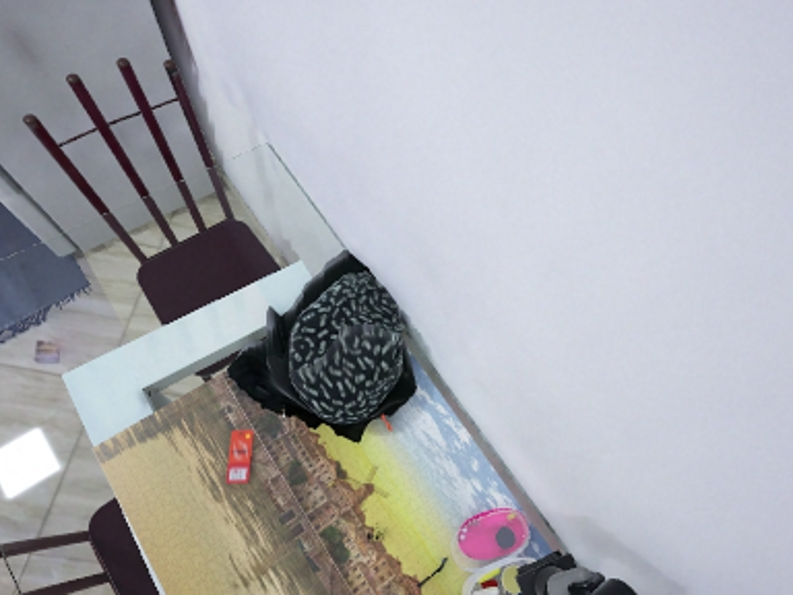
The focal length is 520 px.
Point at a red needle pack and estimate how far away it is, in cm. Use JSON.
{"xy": [240, 476], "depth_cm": 95.5}
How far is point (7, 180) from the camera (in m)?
1.420
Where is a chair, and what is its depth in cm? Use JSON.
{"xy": [81, 89], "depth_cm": 98.3}
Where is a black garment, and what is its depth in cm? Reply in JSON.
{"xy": [273, 360], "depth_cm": 96.4}
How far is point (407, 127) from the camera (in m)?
0.670
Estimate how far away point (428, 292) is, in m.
0.909
